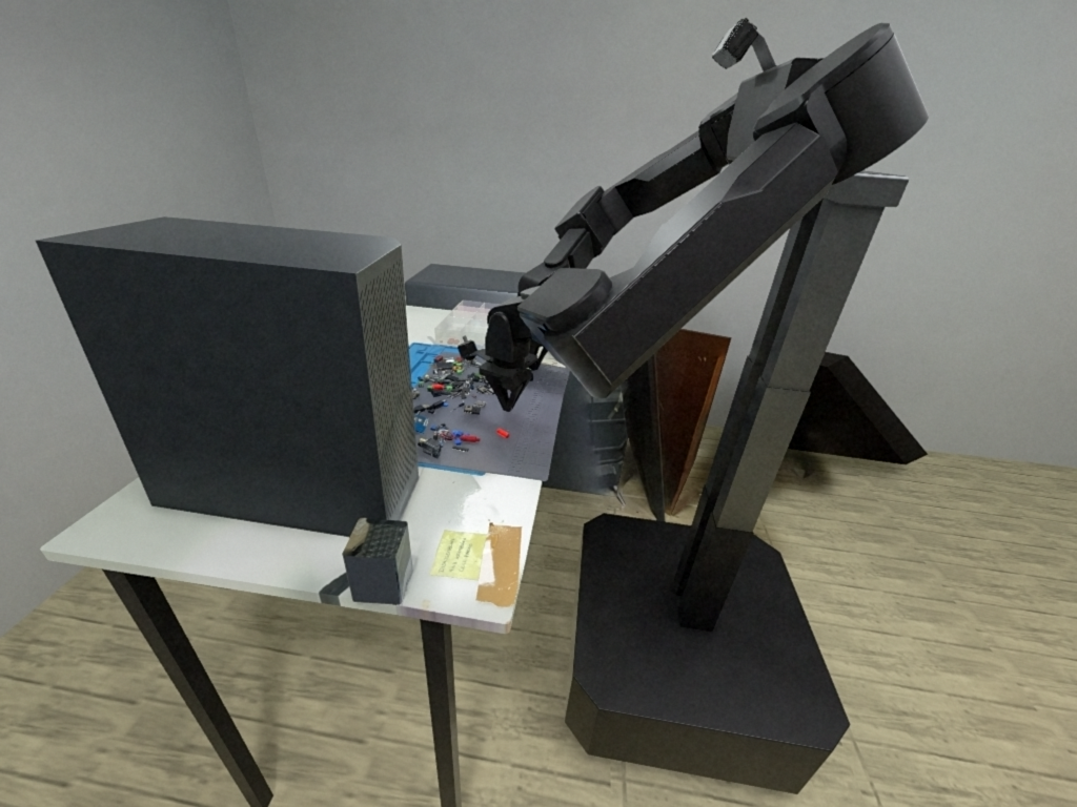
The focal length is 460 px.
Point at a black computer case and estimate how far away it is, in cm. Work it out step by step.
Position in the image: (226, 411)
Opposite edges: (217, 221), (239, 520)
Size in the image = sqrt((239 - 217)**2 + (520 - 221)**2) = 300 px
Real size ~ 38.0 cm
Depth = focal length * real size / size in the image = 460 * 38.0 / 300 = 58.3 cm
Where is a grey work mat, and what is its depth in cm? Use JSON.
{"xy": [540, 412], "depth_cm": 90.2}
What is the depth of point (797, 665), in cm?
109.9
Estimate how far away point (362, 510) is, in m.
0.58
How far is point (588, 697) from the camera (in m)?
1.01
